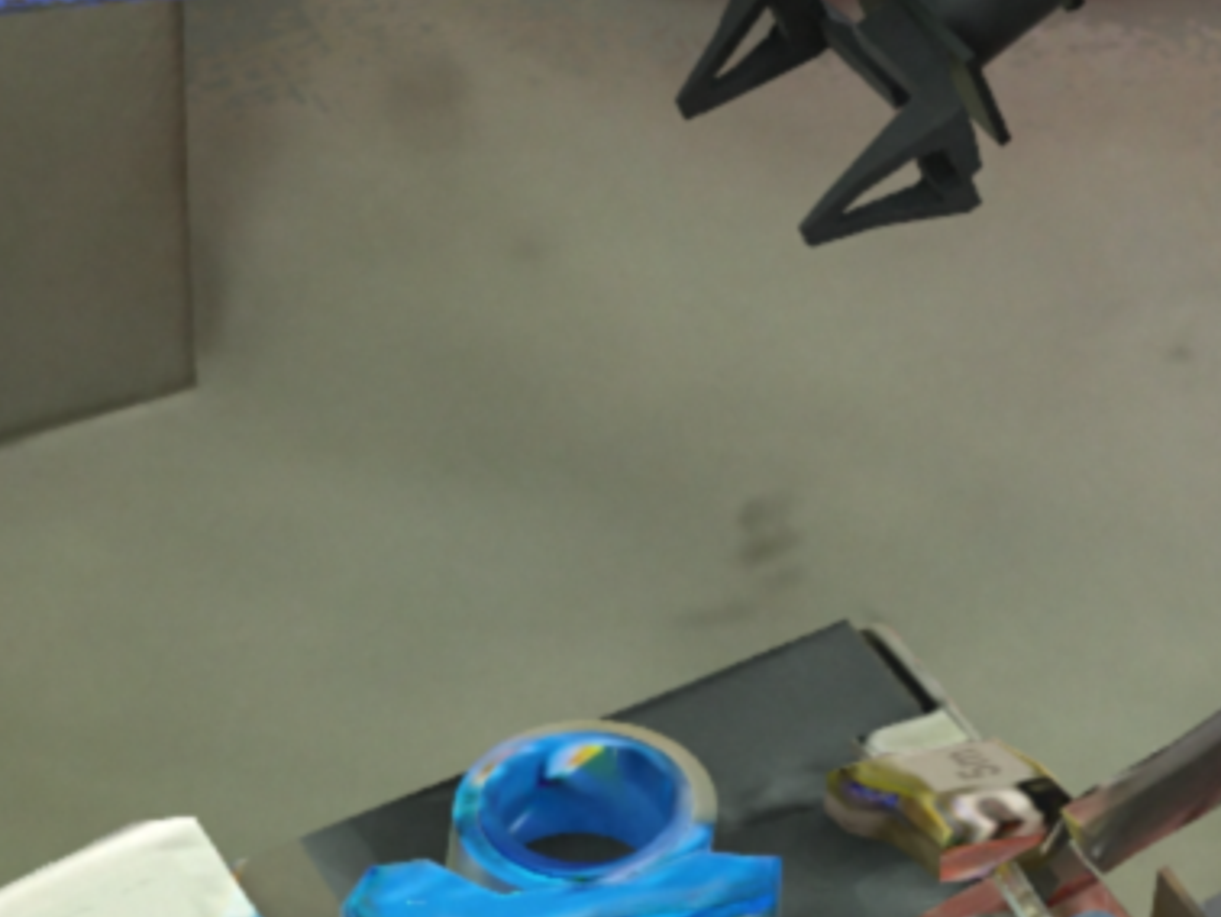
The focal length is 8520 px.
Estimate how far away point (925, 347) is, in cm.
489.2
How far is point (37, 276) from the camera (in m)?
4.71
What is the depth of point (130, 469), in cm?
477.8
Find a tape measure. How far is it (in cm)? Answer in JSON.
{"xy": [977, 795], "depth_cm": 354.6}
